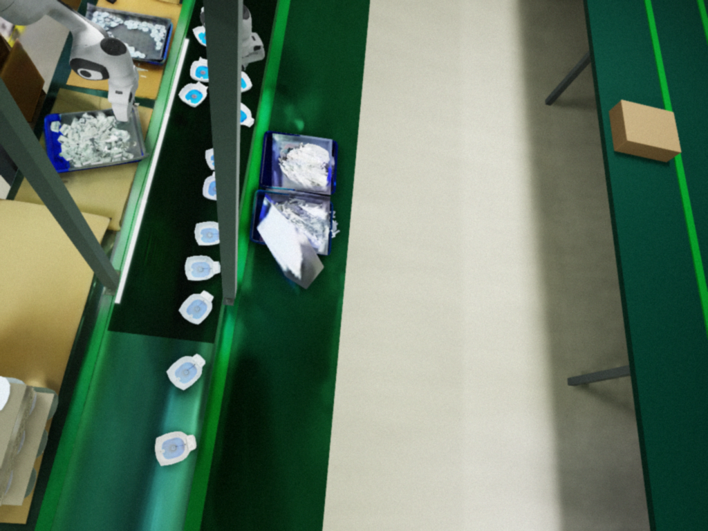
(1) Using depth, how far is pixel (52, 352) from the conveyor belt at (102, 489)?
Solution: approximately 0.45 m
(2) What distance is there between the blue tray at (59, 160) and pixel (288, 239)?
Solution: approximately 0.86 m
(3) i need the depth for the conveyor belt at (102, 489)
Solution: approximately 1.46 m
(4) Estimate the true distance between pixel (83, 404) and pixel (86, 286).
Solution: approximately 0.38 m
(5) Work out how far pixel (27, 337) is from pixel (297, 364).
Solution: approximately 0.86 m
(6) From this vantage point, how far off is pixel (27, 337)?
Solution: approximately 1.55 m
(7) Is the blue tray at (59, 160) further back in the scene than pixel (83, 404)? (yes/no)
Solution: yes
